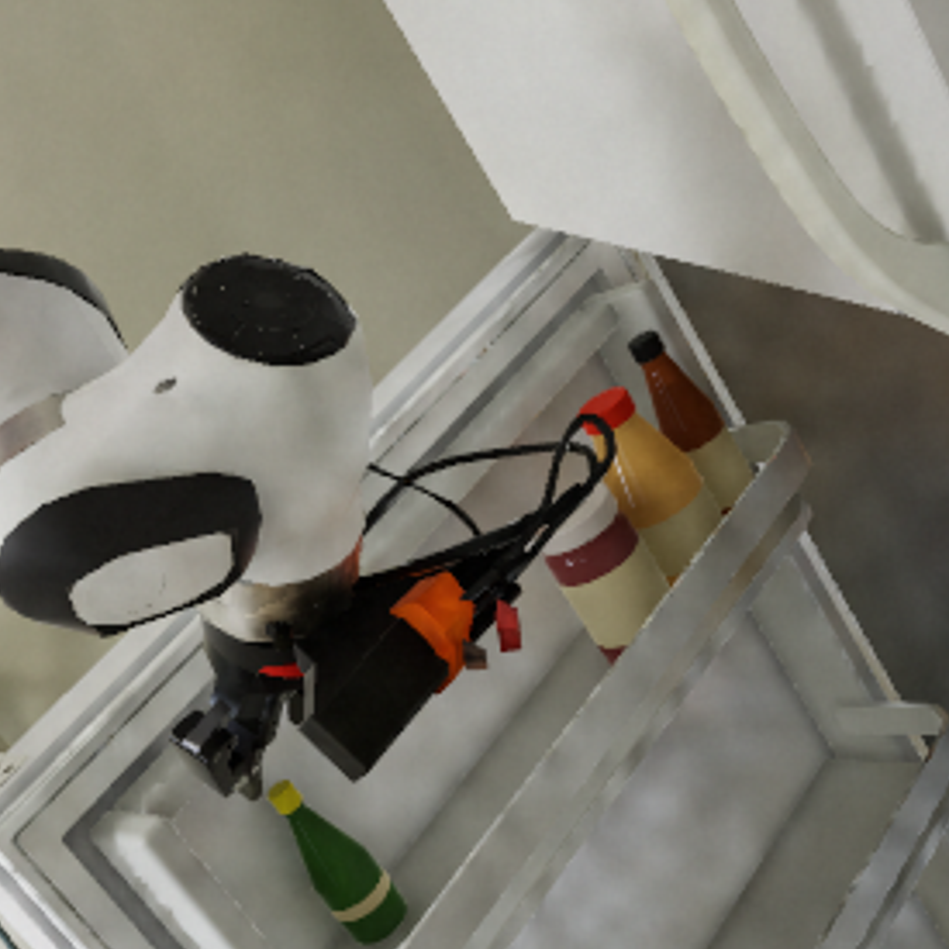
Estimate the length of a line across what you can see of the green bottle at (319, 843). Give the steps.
True size ≈ 13.0 cm
Edges: (272, 785), (392, 934)
Apparent size = √((392 − 272)² + (934 − 785)²) = 191 px
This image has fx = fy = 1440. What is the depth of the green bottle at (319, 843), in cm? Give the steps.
Distance = focal length × true size / apparent size = 1440 × 13.0 / 191 = 98.0 cm
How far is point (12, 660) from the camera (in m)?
1.651
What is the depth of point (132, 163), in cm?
152.4
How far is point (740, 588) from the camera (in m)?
1.037
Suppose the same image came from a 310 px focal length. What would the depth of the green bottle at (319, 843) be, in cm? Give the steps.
Distance = focal length × true size / apparent size = 310 × 13.0 / 191 = 21.1 cm
